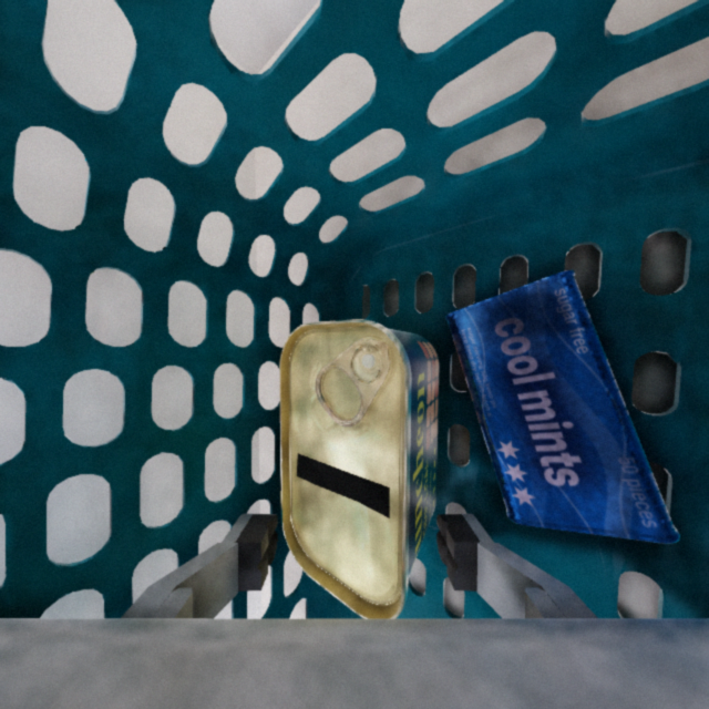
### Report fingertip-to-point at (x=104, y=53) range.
0.276m.

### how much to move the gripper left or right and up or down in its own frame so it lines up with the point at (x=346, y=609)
Left 0.006m, then down 0.085m.

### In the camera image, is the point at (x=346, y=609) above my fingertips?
No.

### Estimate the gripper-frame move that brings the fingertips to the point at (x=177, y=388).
Left 0.120m, then up 0.054m, then forward 0.052m.

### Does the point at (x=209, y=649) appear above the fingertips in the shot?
No.

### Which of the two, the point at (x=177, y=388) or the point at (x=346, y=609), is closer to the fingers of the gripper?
The point at (x=346, y=609).

